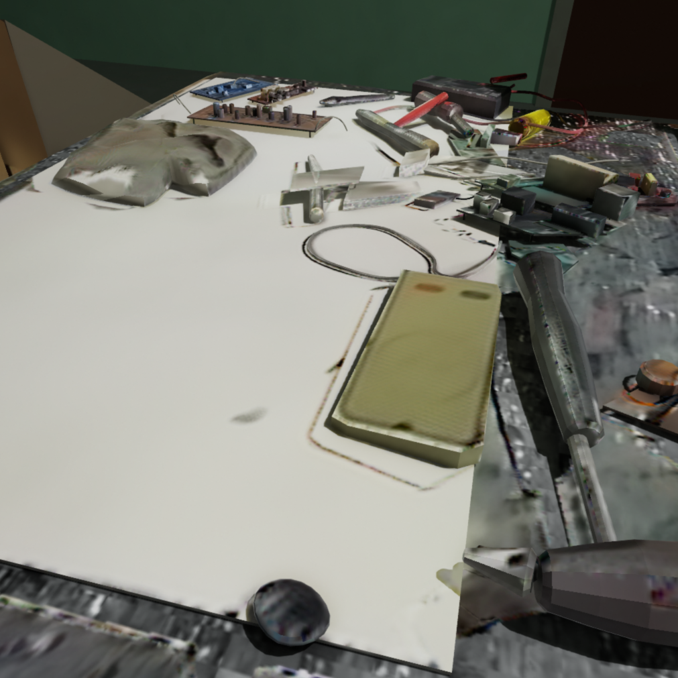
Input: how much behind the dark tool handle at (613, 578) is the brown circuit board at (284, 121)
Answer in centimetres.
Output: 47.5
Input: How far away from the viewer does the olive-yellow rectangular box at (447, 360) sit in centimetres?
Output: 33.5
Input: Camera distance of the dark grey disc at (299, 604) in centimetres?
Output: 22.4
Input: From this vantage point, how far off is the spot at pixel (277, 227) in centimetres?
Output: 49.0
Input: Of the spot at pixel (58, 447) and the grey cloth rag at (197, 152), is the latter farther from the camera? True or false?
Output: true
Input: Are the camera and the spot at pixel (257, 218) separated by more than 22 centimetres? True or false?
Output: true
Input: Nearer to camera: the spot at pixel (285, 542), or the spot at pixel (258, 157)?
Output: spot at pixel (285, 542)
